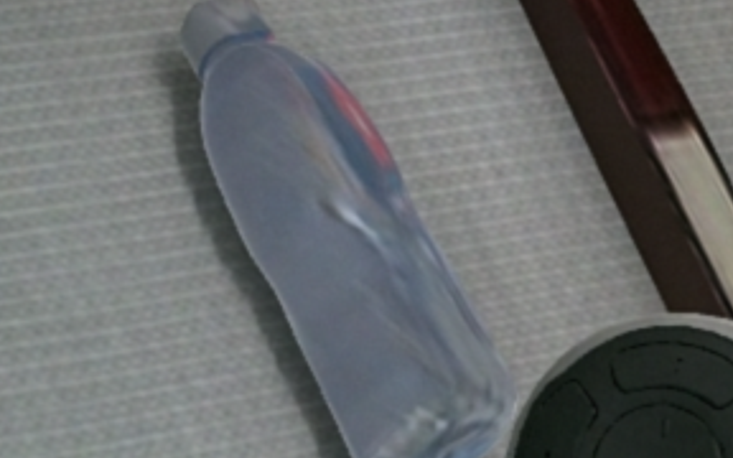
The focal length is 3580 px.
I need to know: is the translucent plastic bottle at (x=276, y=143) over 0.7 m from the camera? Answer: Yes
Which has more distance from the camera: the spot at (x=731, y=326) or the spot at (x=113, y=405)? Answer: The spot at (x=113, y=405), it's more distant.
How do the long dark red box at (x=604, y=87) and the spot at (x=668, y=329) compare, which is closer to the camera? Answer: Should be the spot at (x=668, y=329).
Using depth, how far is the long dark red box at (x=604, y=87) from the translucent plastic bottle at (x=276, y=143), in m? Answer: About 0.16 m apart.
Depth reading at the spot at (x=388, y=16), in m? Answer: 1.33 m or so.
